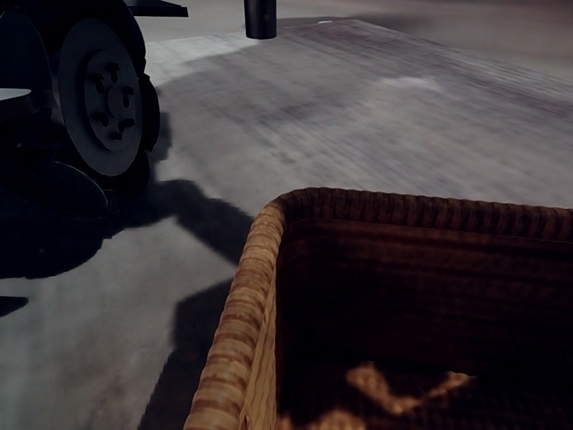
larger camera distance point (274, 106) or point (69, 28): point (274, 106)
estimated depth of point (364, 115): 50.8 cm
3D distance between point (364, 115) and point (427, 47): 45.6 cm
